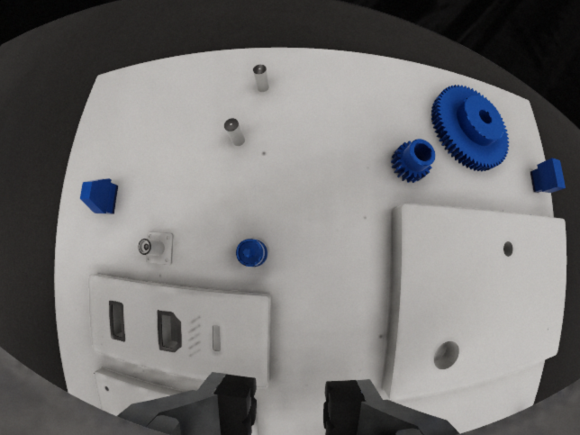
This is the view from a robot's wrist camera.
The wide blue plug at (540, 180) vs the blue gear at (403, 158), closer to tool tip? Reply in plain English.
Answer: Closest is the blue gear.
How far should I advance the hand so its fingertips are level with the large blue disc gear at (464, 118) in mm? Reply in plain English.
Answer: Around 37 millimeters forward.
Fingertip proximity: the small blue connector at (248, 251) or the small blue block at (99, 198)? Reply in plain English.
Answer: Closest is the small blue connector.
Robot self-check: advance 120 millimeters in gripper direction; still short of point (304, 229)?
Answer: No
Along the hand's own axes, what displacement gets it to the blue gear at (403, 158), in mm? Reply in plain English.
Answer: The gripper should go 59 millimeters right, 101 millimeters up and 41 millimeters forward.
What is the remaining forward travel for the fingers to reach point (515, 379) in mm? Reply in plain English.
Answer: Around 54 millimeters to go.
